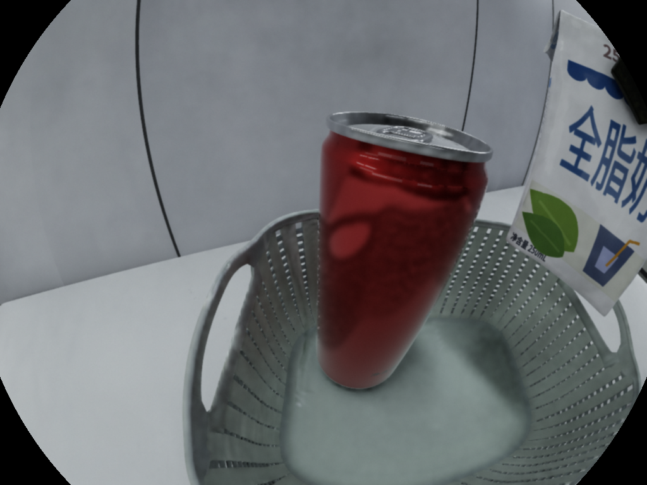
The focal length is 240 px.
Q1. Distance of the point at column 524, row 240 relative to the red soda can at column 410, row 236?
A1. 0.067 m

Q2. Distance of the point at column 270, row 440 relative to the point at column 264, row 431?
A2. 0.010 m

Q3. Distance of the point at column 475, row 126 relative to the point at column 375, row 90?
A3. 0.211 m

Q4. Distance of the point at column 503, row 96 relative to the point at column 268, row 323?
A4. 0.498 m

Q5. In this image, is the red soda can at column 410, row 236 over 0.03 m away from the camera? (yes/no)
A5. Yes

